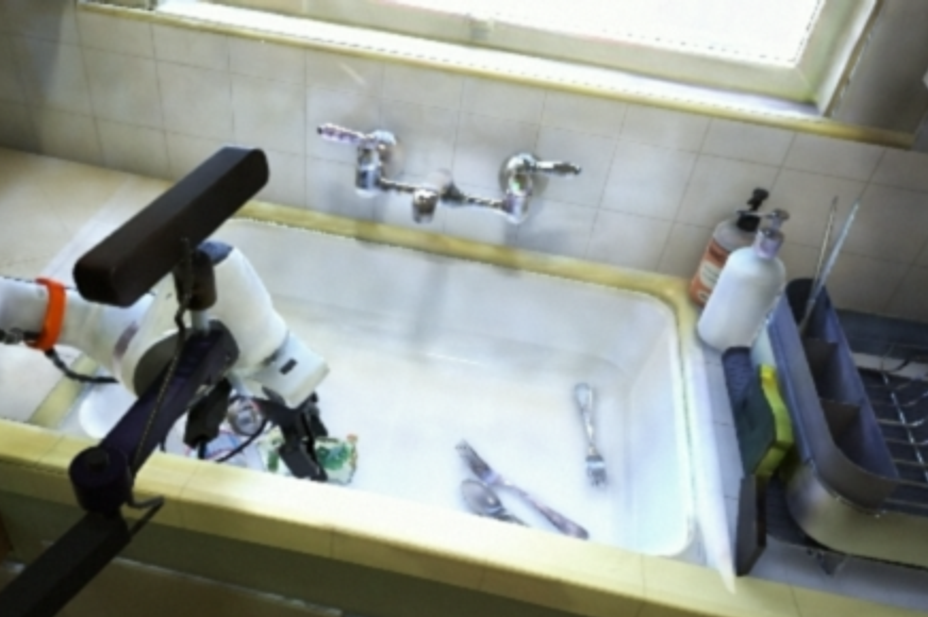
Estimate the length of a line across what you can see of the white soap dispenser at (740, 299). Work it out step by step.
Actual size ≈ 13.8 cm
Opposite edges: (716, 348), (762, 257)
Size in the image = √((762 − 716)² + (348 − 257)²) = 102 px
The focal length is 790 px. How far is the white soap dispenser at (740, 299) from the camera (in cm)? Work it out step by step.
Depth = focal length × actual size / size in the image = 790 × 13.8 / 102 = 106.9 cm
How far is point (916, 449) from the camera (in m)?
0.88
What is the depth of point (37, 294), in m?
0.78
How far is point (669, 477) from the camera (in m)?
0.96
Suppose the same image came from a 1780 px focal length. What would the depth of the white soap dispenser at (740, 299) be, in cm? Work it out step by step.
Depth = focal length × actual size / size in the image = 1780 × 13.8 / 102 = 240.8 cm
